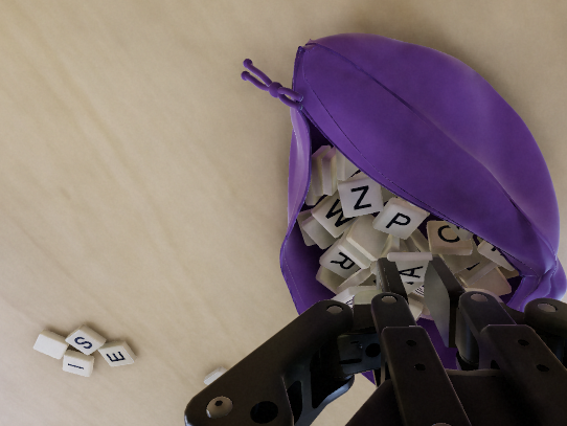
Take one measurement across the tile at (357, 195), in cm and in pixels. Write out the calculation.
True size ≈ 1.9 cm
Endpoints: (340, 199), (380, 191)
Apparent size = √((380 − 340)² + (199 − 191)²) = 41 px
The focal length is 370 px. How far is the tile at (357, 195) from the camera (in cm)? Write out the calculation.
Distance from the camera = focal length × true size / apparent size = 370 × 1.9 / 41 = 17.1 cm
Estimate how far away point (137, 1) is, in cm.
15.4
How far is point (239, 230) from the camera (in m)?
0.21
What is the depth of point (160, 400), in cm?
28.4
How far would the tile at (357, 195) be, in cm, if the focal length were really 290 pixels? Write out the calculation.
Distance from the camera = focal length × true size / apparent size = 290 × 1.9 / 41 = 13.4 cm
